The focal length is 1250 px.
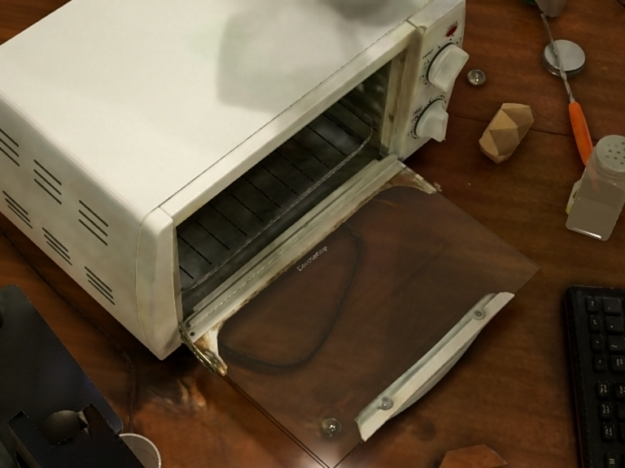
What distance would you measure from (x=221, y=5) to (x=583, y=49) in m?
0.446

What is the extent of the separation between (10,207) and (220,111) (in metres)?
0.230

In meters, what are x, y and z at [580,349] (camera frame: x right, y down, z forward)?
(0.232, 0.100, 1.077)

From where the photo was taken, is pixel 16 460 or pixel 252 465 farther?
pixel 252 465

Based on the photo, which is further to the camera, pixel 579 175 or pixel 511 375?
pixel 579 175

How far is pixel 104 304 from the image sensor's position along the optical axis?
3.468 ft

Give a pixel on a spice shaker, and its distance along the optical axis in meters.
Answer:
(603, 208), 1.124 meters

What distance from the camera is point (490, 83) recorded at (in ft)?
4.148

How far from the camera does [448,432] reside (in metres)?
1.048

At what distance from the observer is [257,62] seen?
995mm

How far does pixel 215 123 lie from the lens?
95.7cm

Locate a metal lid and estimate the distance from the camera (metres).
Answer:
(573,60), 1.273 metres

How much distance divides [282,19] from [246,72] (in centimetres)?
6.6

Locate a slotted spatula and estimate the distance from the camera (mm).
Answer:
[552,6], 1310 mm

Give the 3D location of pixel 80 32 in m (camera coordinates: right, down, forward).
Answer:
(-0.187, -0.162, 1.003)

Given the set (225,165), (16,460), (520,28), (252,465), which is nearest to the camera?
(16,460)

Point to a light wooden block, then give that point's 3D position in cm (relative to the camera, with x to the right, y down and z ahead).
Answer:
[514, 115], at (19.6, -11.5, 120.8)

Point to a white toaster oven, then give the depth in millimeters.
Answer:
(202, 157), 938 millimeters

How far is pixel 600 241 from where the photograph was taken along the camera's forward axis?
116.4 cm

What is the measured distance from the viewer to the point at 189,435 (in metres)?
1.034

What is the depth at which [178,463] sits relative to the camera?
3.347 feet

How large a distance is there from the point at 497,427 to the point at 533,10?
49.0 centimetres
